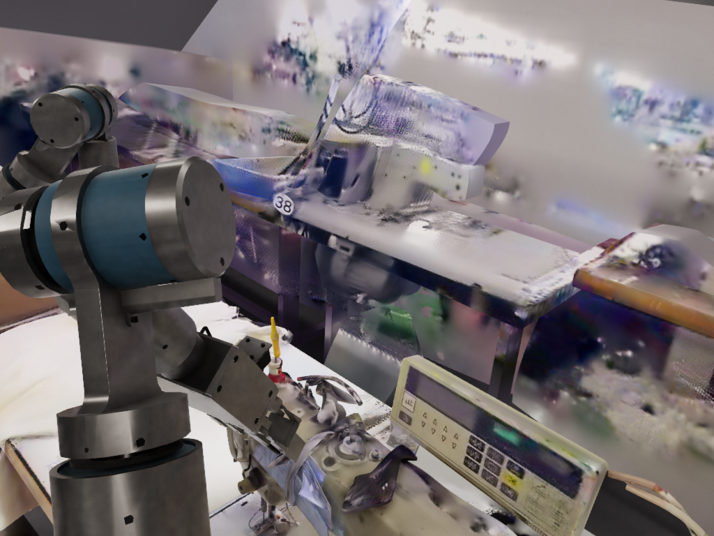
### Let me check the distance from the sewing machine @ 558,502 to the cloth strip @ 291,486. Say it as you would aloud.
Two hundred eighty-four millimetres.

### Please report the distance between the lens and the cloth strip @ 291,486. Say it as you would aloud.
Six hundred sixty-two millimetres.

### Please tell me the depth of the spot at pixel 276,393 as seen from the camera. Say it as you would aloud.
Four hundred seventy-nine millimetres.

### If I'm looking through this camera, how far away is the sewing machine @ 558,502? Say it as you would aloud.
Five hundred forty-eight millimetres.

### Give the depth of the spot at pixel 129,519 relative to the camera. Say it as you would aloud.
Two hundred sixty-three millimetres.

### Now find how far the spot at pixel 129,519 is from the spot at pixel 330,489. Say it as you would aloud.
Three hundred ninety-four millimetres.

### Let me know the depth of the spot at pixel 330,489. Say it as you would aloud.
Six hundred thirty-one millimetres.

### how far the spot at pixel 222,319 from the spot at pixel 66,251
Say it as you would aloud.
One thousand forty-six millimetres.

